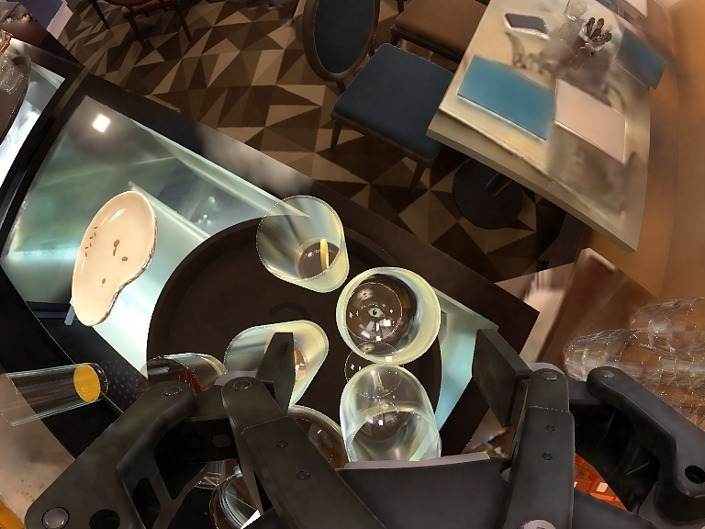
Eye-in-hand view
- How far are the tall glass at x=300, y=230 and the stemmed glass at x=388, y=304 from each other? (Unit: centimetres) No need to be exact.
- 11 cm
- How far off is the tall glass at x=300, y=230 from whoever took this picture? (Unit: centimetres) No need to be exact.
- 31 cm
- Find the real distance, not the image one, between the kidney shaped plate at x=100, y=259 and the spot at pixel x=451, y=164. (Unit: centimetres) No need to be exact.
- 164 cm
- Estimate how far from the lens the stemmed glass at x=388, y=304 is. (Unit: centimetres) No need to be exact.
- 27 cm
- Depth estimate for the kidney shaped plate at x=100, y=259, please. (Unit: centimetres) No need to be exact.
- 39 cm
